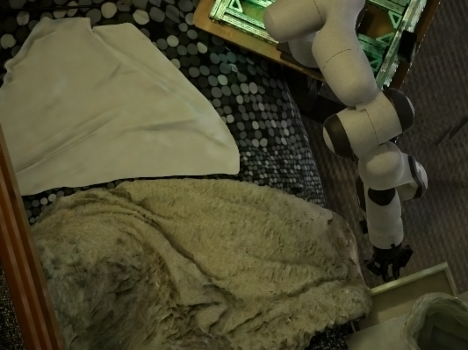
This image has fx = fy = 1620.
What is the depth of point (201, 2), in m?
4.32
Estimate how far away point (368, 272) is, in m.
4.91
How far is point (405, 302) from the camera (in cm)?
431.5
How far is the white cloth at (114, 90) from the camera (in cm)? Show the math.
Physical span ≈ 40.7 cm
Opposite edges: (108, 25), (123, 178)
Span in the image = sqrt((123 - 108)^2 + (178 - 25)^2) = 154 px
Distance = focal length * physical span / span in the image = 1620 * 40.7 / 154 = 428.1 cm
